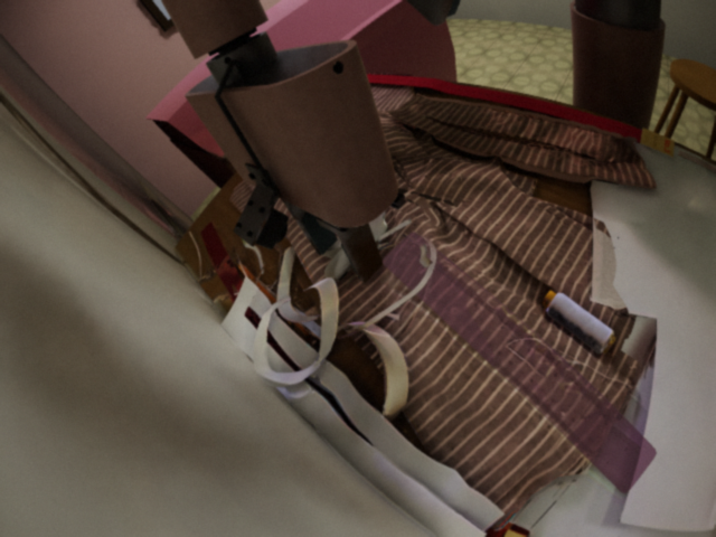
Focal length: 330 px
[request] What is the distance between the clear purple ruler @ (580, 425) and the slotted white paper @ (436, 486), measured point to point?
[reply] Around 10.2cm
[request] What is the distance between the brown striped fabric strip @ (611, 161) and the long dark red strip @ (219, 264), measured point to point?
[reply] Around 47.2cm
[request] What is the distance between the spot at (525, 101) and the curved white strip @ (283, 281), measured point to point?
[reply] Around 36.1cm
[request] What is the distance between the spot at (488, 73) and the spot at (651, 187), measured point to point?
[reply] Around 183.3cm
